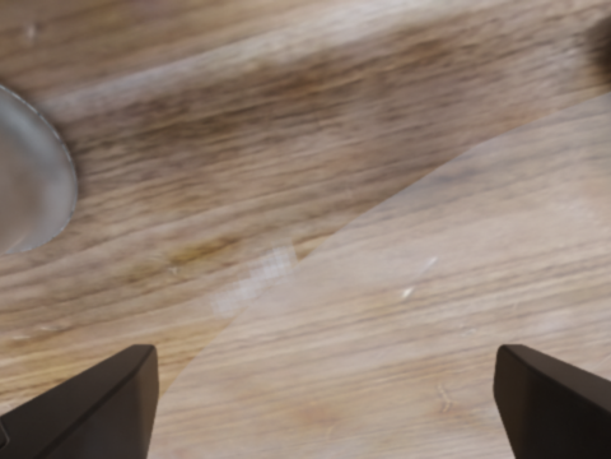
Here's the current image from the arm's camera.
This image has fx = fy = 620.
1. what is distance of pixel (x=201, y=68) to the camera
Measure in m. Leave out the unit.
0.193
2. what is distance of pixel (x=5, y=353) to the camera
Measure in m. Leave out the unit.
0.275
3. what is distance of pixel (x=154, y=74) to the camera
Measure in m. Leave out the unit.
0.195
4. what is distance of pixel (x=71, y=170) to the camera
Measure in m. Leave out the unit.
0.213
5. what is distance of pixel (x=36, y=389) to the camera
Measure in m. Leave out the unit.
0.290
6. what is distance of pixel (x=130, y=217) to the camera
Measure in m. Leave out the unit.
0.228
